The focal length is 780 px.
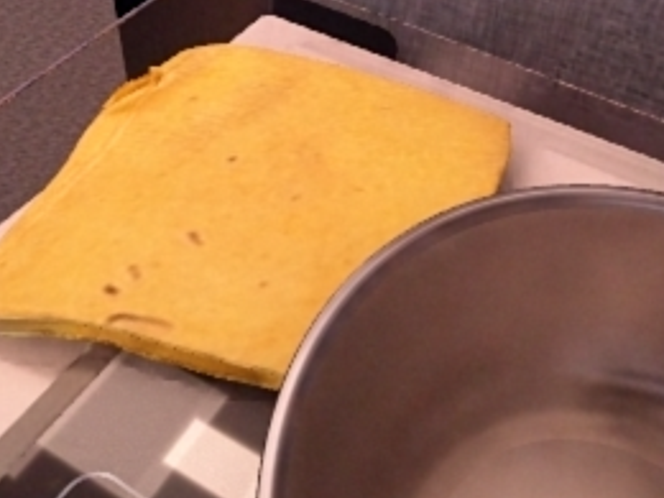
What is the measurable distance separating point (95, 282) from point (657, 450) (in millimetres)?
125

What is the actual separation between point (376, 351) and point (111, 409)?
0.197ft

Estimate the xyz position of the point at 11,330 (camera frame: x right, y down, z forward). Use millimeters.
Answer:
(-70, 16, 182)

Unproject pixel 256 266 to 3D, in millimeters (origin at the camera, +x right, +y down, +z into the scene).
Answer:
(-17, 3, 183)

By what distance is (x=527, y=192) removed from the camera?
145 mm

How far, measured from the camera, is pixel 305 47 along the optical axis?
0.856 ft

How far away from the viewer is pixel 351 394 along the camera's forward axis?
0.473 ft

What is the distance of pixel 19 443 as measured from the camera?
0.543 feet

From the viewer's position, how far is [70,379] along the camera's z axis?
174 mm

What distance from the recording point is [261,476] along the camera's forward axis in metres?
0.110

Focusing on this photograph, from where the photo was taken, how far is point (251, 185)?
0.199 meters

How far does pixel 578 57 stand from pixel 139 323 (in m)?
0.219

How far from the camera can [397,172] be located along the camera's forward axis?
20.1 cm

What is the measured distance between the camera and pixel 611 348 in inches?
6.69

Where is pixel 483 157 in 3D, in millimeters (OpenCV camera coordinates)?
(41, -25, 208)
